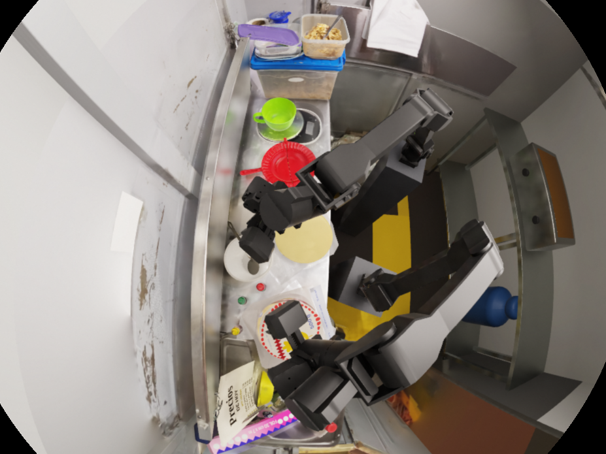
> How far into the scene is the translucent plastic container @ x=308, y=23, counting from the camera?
588 mm
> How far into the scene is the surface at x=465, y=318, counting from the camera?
1264 mm
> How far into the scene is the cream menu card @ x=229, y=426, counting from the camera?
428 mm
